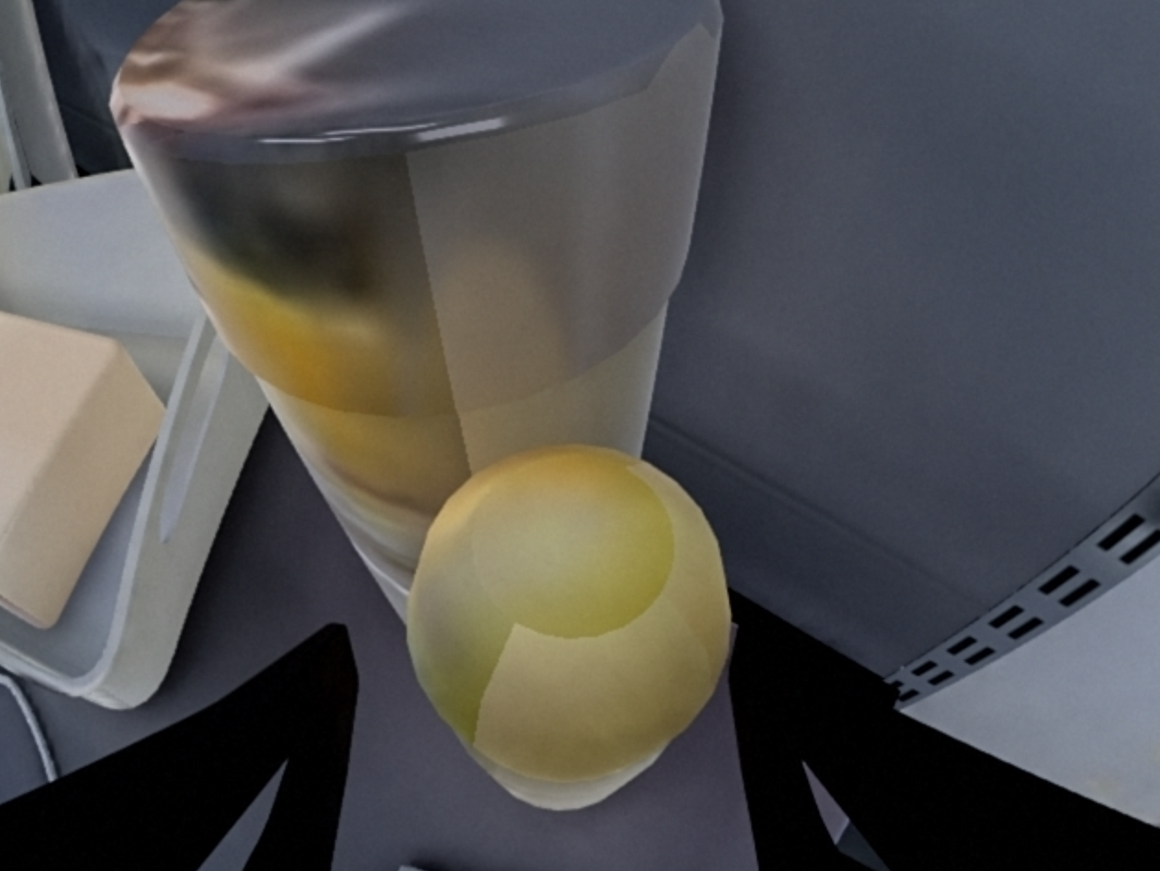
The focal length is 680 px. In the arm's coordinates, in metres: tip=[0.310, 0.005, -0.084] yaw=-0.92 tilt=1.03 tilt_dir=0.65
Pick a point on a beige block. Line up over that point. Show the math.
Beige block: pixel (13, 516)
Spot straight below the gripper: (543, 670)
Gap right in the picture ≈ -0.180 m
Gap up in the picture ≈ 0.048 m
Picture right, in the arm's axes = (cos(yaw), sin(yaw)) = (cos(-0.92), sin(-0.92)) = (0.606, -0.796)
Picture up, in the arm's axes = (-sin(yaw), cos(yaw)) = (0.796, 0.606)
Move = gap right × picture right + gap up × picture up = -0.180 × (0.606, -0.796) + 0.048 × (0.796, 0.606) = (-0.071, 0.172) m
Target = tip + move = (0.310, 0.005) + (-0.071, 0.172) = (0.239, 0.177) m
Distance to move = √((-0.071)² + 0.172²) = 0.186 m
Already lined up (within 0.02 m)? 0.186 ≥ 0.02, so no
